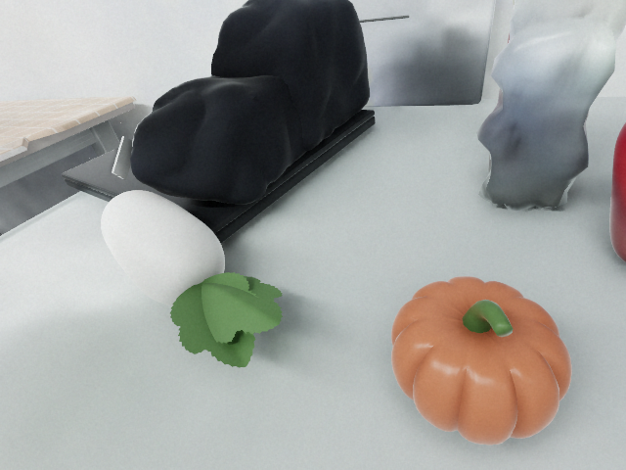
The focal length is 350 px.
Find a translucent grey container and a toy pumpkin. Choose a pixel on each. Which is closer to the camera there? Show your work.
Translucent grey container: at (563, 46), depth ~ 17.2 cm
Toy pumpkin: at (517, 364), depth ~ 10.9 cm
Comparison: 10.9 < 17.2
Closer: toy pumpkin
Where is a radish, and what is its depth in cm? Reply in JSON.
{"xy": [205, 295], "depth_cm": 17.8}
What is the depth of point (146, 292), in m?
0.192
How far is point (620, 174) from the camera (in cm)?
16.2
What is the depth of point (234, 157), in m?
0.238
